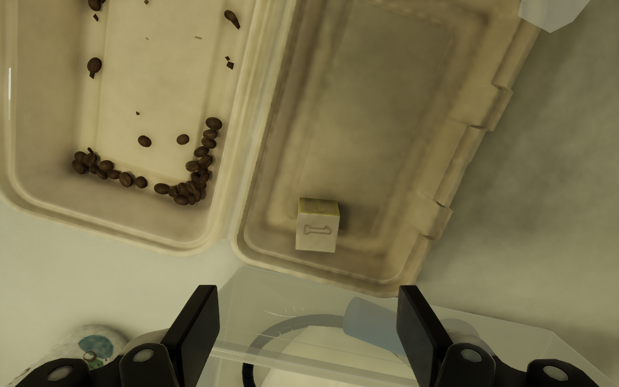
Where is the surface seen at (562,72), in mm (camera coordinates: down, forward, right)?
(-86, 231, 180)

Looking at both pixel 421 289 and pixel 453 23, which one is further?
pixel 421 289

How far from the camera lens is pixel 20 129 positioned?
0.706 feet

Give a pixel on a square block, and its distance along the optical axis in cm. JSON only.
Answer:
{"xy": [310, 220], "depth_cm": 22.8}

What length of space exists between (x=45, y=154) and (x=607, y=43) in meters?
0.41

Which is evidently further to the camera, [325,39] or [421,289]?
[421,289]

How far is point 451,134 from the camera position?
0.22 m

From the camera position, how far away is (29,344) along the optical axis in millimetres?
314

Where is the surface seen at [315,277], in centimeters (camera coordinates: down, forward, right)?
(6.4, 24.7, 0.4)

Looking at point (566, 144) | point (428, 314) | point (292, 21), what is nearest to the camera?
point (428, 314)

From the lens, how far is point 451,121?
0.23 meters

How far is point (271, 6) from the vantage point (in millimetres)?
182

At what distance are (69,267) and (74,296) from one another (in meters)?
0.03

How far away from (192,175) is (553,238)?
0.976 feet

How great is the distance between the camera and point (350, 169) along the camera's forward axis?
24.4 centimetres

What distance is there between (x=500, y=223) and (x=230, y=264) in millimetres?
229

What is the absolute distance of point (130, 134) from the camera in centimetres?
24.7

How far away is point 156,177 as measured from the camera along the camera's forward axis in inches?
10.21
